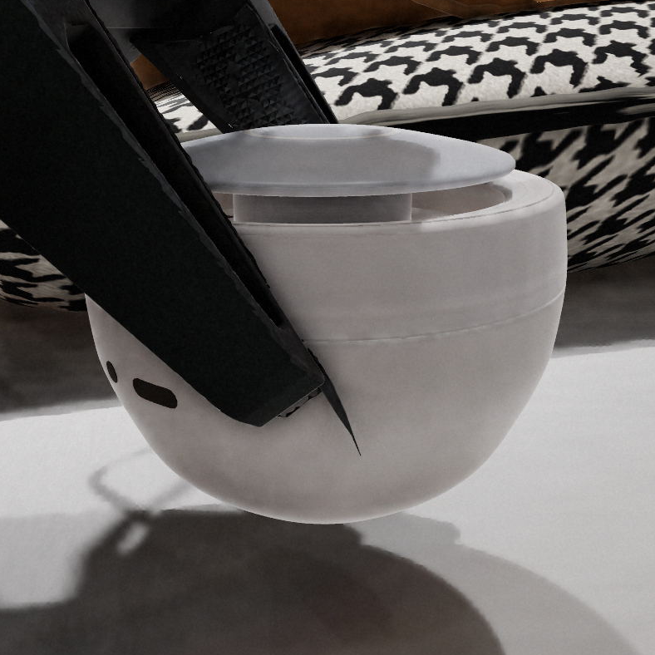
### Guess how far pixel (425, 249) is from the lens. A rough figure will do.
11cm.

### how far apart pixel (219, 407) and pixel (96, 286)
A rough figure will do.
2cm.

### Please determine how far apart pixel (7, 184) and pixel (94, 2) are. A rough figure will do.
5cm.

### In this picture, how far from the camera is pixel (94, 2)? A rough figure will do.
14cm.

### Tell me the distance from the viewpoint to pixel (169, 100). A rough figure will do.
33cm.

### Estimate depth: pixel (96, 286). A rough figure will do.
11cm.

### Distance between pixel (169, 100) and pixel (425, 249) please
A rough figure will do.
24cm.

